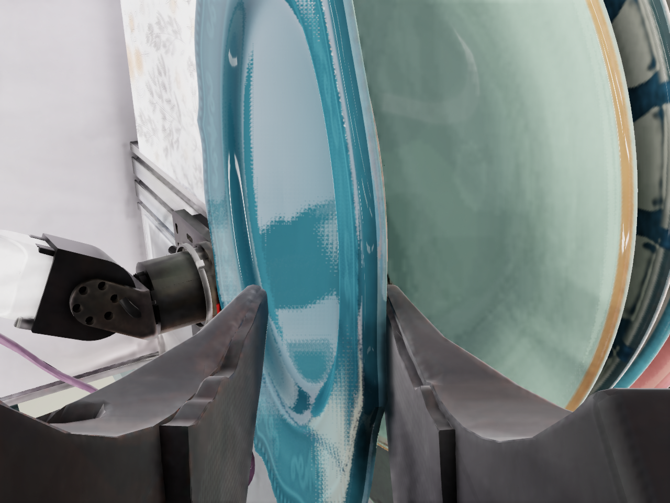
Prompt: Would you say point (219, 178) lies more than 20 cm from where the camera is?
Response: yep

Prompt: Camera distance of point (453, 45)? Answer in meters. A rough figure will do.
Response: Point (453, 45) sits about 0.18 m away.

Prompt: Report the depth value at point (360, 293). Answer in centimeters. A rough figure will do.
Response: Roughly 12 cm.

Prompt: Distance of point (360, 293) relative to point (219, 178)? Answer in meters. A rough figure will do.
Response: 0.18 m

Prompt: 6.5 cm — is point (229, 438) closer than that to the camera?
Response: nope

